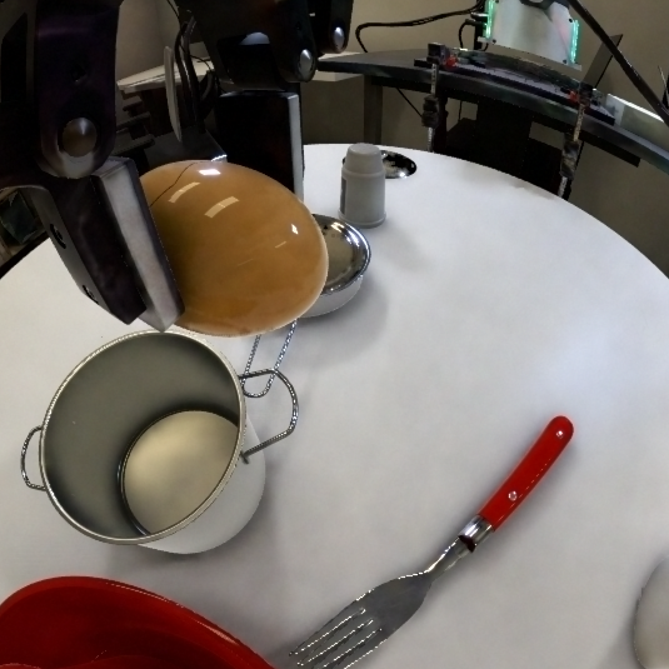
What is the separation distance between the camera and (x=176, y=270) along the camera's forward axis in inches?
2.48

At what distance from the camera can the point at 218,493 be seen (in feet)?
0.330

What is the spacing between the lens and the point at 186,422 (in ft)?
0.611

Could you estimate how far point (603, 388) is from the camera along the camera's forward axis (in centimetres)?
20.2

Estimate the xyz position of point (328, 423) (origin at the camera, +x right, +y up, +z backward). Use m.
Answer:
(-0.003, -0.049, -0.190)

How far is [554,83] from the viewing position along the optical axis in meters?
0.440

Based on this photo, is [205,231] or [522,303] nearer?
[205,231]

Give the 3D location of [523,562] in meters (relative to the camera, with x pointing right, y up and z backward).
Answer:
(0.103, -0.117, -0.138)

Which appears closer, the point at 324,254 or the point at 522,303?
the point at 324,254

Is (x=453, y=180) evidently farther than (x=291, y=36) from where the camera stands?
Yes

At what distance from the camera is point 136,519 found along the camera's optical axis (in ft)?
0.482

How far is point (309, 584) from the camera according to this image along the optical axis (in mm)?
135

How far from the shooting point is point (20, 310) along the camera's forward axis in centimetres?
24.6

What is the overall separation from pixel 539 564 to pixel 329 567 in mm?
113

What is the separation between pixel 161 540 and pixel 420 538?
0.393 ft

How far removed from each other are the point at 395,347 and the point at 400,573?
0.446ft

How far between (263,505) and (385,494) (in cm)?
6.3
